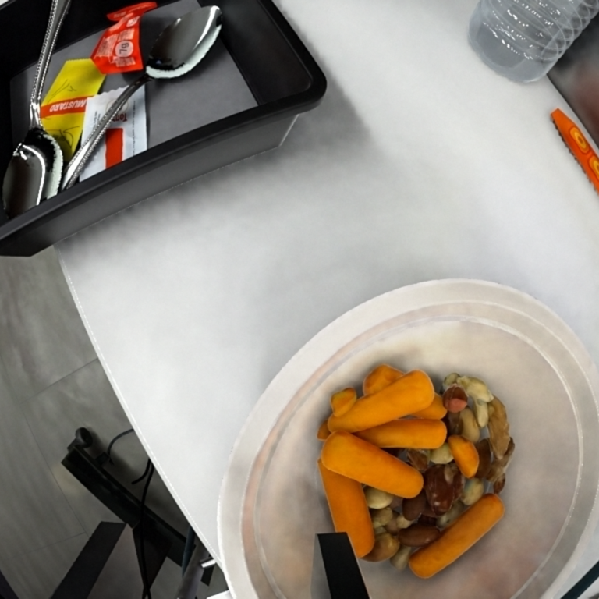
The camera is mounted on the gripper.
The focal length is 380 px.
Depth-wise, along the approach, the baby carrot @ (x=362, y=456) lies in front of the fingers by six centimetres.
To bring the tool in line with the red packet @ (x=107, y=59), nudge it left.
Depth-wise, along the approach, the red packet @ (x=107, y=59) lies in front of the fingers by eleven centimetres.
Lining my fingers up with the metal utensil @ (x=196, y=29) takes a sideways move of three centimetres to the left.
Laterally, the baby carrot @ (x=362, y=456) lies away from the gripper tips by four centimetres to the right.
Laterally, the metal spoon @ (x=23, y=173) lies away from the gripper tips by twelve centimetres to the left.
